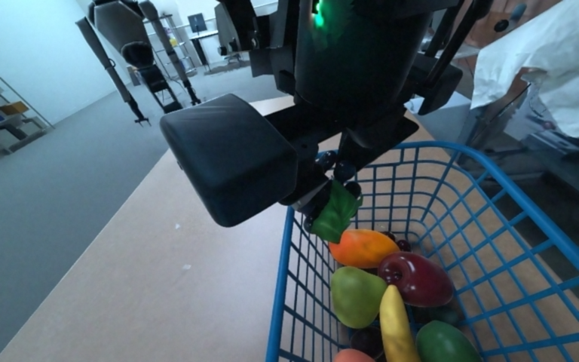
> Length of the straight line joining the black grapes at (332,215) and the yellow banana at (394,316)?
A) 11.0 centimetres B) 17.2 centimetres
B)
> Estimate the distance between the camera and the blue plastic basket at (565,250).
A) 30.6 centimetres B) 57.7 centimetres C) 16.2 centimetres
C)
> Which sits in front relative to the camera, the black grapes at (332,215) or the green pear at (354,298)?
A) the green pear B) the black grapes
B)
